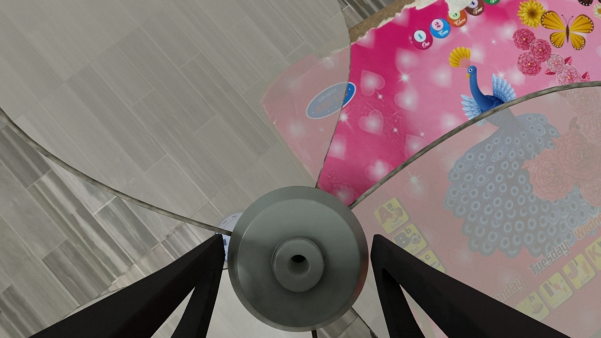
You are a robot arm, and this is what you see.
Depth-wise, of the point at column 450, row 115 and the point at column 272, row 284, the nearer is the point at column 272, row 284.
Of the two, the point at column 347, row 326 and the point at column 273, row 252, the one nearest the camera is the point at column 273, row 252.
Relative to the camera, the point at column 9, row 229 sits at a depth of 48.8 cm.
